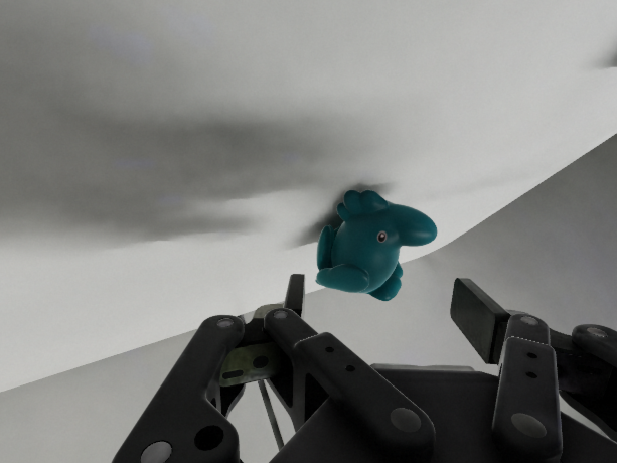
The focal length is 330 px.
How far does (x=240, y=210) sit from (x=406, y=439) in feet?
0.396

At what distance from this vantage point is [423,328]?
445 millimetres

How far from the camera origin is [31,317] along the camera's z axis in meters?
0.178

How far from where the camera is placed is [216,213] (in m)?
0.154

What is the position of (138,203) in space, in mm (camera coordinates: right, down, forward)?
(-64, -10, 125)

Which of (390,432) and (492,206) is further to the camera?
(492,206)

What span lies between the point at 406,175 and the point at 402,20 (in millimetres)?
111

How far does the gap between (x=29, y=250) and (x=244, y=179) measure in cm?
8.5

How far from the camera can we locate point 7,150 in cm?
8.5

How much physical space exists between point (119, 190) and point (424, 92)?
12.0 centimetres

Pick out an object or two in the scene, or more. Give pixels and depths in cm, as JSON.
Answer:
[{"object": "dark teal toy", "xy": [365, 239], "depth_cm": 18.3}]

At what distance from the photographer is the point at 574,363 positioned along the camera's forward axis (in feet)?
0.348

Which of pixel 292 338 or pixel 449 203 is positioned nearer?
pixel 292 338

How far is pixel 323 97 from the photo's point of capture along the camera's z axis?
0.364 feet

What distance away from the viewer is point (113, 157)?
0.328 feet

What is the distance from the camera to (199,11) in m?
0.072

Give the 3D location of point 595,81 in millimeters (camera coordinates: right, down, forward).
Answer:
(157, -82, 180)

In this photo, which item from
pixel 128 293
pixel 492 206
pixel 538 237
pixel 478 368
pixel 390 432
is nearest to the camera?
pixel 390 432
